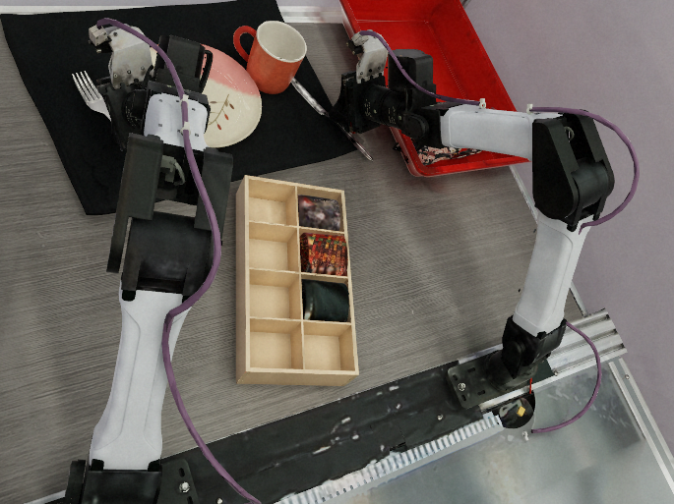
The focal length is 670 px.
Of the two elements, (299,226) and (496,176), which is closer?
(299,226)

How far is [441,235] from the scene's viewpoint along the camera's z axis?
1.193 metres

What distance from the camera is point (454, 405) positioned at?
40.96 inches

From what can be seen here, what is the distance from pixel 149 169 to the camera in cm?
60.3

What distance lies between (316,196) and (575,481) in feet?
2.049

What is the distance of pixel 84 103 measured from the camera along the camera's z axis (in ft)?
3.455

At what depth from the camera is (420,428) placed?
1002 millimetres

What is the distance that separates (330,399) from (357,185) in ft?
1.274

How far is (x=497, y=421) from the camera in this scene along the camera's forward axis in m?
1.061

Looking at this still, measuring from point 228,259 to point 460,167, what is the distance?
1.454 feet

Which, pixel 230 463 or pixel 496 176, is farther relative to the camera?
pixel 496 176

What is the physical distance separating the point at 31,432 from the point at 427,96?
2.302 feet

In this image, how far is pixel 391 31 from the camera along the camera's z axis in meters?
1.384

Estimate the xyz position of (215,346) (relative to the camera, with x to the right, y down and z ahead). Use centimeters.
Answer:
(-16.7, 13.2, 95.6)

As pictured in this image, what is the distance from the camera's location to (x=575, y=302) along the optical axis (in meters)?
1.238

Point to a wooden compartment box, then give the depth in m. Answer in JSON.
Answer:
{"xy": [267, 224], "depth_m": 1.010}

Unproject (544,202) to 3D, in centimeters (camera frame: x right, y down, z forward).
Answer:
(26.5, -6.3, 83.9)

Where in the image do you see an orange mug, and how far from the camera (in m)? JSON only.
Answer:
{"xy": [278, 63], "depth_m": 1.113}

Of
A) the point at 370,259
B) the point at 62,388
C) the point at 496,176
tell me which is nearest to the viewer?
the point at 62,388
